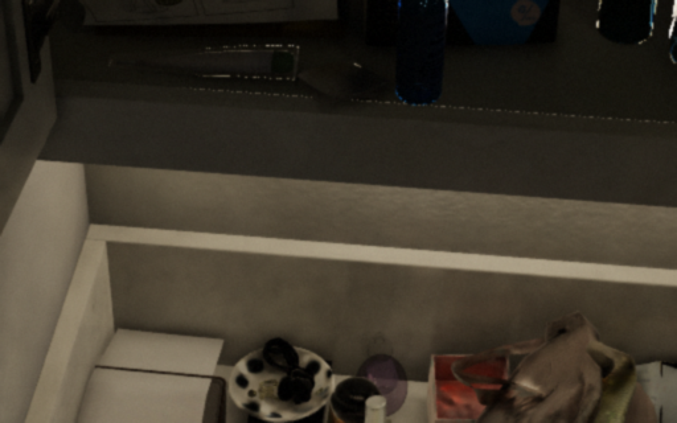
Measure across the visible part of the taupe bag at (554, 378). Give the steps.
Real size ~ 12.7 cm
Endpoints: (485, 407), (613, 354)
Size in pixels = sqrt((613 - 485)**2 + (407 - 354)**2) = 139 px
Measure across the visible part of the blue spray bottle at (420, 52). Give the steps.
Real size ~ 3.1 cm
Endpoints: (396, 51), (444, 53)
Size in pixels = sqrt((444 - 396)**2 + (53 - 51)**2) = 48 px
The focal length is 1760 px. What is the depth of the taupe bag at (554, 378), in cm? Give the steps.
Distance from the camera = focal length * real size / size in pixels = 1760 * 12.7 / 139 = 160.8 cm
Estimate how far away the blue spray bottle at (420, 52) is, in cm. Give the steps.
Distance from the camera = focal length * real size / size in pixels = 1760 * 3.1 / 48 = 113.7 cm
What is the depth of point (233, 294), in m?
1.670
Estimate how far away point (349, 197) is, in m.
1.607
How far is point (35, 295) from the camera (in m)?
1.469
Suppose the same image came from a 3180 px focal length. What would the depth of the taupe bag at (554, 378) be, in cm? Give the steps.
Distance from the camera = focal length * real size / size in pixels = 3180 * 12.7 / 139 = 290.5 cm
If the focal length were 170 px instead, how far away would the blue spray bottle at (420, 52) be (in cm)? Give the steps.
Distance from the camera = focal length * real size / size in pixels = 170 * 3.1 / 48 = 11.0 cm
